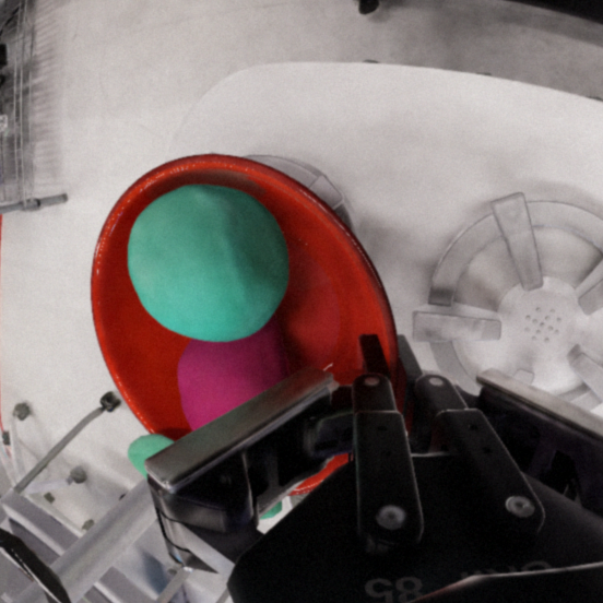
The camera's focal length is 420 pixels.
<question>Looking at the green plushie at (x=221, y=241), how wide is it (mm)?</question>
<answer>The green plushie at (x=221, y=241): about 66 mm.</answer>
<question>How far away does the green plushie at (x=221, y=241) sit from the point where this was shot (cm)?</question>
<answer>The depth is 14.6 cm.</answer>
